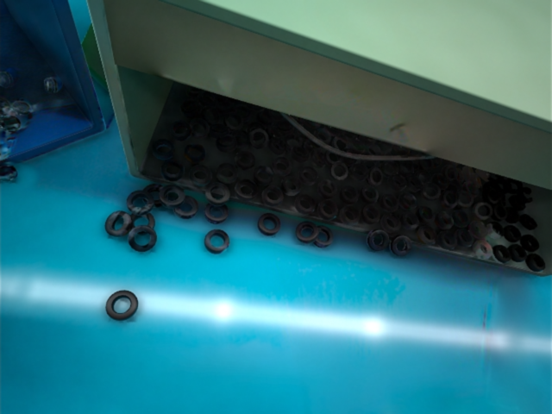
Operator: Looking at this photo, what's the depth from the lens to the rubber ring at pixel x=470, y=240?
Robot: roughly 0.577 m
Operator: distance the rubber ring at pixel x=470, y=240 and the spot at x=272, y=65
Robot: roughly 0.486 m
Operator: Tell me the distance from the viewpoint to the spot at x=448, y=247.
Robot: roughly 0.556 m
